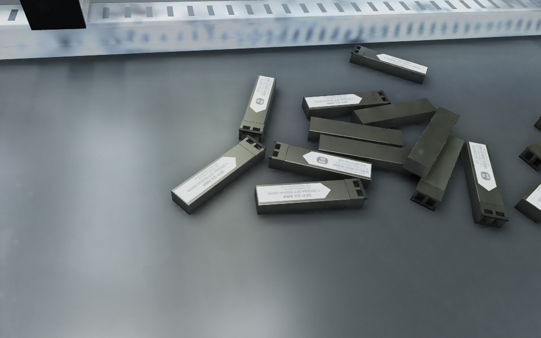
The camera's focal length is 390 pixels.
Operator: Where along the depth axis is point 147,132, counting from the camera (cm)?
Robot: approximately 23.2 centimeters
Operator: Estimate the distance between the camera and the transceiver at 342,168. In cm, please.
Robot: approximately 21.4 centimeters
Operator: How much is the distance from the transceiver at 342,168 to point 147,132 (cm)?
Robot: approximately 11.6 centimeters
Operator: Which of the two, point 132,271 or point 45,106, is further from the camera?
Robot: point 45,106
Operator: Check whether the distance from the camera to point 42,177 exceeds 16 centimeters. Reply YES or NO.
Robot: YES
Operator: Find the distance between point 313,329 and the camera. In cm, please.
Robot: approximately 16.3 centimeters
